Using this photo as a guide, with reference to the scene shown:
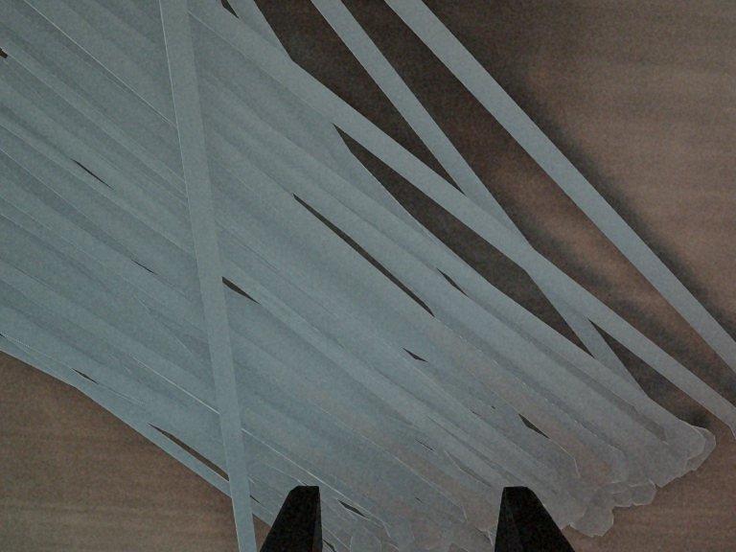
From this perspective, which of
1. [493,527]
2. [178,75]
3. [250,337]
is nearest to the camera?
[178,75]

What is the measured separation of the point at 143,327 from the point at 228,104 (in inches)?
1.36

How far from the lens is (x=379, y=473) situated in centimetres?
13.1

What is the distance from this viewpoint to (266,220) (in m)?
0.104

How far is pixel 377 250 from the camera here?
104mm

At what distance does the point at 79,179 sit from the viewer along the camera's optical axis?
9.9 cm

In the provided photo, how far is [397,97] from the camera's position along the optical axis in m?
0.097

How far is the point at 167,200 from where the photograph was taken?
0.101 metres

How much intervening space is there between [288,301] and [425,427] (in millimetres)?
28

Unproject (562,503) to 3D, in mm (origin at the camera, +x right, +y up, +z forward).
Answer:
(29, -34, 130)

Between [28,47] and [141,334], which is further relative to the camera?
[141,334]

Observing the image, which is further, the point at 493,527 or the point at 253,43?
the point at 493,527

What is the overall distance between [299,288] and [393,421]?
0.087 feet

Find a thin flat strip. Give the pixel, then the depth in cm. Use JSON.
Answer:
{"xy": [480, 512], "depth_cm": 12.8}

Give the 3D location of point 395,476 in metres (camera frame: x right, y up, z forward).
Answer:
(0.004, -0.031, 0.131)

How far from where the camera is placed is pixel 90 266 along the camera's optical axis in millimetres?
105

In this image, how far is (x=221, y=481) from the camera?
13.2cm

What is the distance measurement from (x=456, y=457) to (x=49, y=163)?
0.069 m
